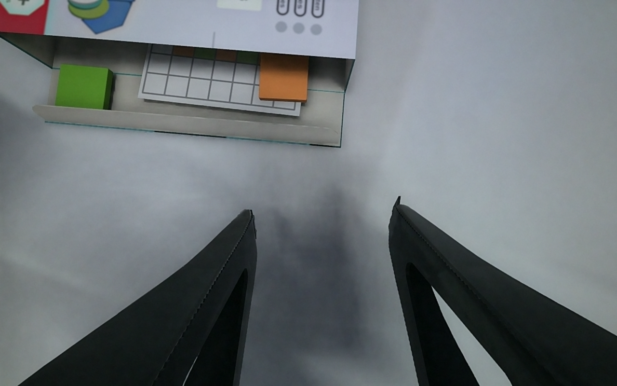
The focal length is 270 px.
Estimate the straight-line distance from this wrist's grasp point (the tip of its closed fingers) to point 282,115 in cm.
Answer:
8.2

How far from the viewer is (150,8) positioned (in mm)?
124

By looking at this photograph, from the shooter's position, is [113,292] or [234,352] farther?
[113,292]

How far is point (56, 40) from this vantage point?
6.07 inches

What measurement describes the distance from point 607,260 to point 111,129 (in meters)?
0.287

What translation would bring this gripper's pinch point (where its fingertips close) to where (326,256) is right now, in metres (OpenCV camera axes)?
(0.004, 0.026, 0.055)

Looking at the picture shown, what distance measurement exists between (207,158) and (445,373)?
5.50 inches

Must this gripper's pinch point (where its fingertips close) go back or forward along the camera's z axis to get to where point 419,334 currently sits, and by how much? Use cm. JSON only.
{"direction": "back", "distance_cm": 2.1}

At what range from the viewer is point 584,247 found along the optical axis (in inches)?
5.97

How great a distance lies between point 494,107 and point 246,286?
166mm

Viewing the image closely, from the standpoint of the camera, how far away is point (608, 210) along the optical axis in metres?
0.153

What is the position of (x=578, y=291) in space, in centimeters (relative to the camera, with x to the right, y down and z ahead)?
(14.9, 5.4, 15.0)

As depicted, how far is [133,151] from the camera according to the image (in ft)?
0.498

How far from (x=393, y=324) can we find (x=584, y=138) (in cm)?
15.3

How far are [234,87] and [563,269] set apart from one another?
208mm

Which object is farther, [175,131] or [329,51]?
[175,131]

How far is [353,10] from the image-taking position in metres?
0.125

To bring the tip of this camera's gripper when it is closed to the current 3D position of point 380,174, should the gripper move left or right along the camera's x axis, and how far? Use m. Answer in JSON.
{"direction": "right", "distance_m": 0.035}

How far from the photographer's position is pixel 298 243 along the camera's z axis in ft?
0.490

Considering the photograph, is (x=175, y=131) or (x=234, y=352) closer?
(x=234, y=352)

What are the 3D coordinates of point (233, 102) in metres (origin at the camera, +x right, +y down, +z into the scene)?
(-0.041, -0.049, 0.147)

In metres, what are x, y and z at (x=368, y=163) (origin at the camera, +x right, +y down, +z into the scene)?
(0.034, -0.017, 0.153)

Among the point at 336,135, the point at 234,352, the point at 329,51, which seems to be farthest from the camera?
the point at 336,135

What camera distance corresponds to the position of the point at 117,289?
5.75 inches

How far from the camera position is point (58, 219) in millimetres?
148

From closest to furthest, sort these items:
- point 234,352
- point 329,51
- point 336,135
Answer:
1. point 234,352
2. point 329,51
3. point 336,135

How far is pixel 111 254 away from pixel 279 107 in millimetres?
121
